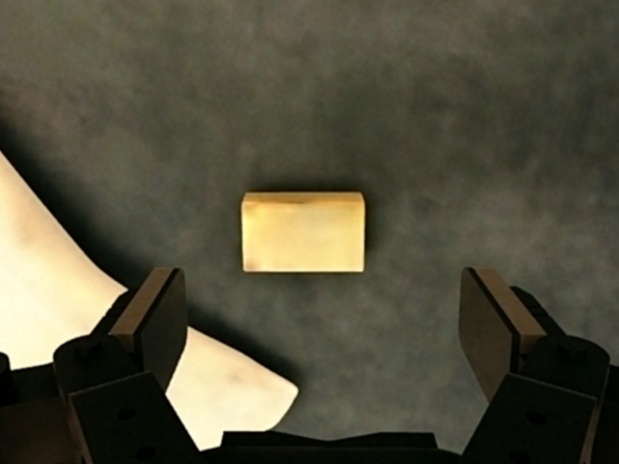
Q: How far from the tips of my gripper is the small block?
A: about 4.5 cm
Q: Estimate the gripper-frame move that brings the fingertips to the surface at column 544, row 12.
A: 7.3 cm to the right, 7.5 cm up, 6.2 cm forward
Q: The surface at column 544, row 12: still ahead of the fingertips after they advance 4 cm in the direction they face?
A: yep
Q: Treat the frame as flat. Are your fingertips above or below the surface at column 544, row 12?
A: below
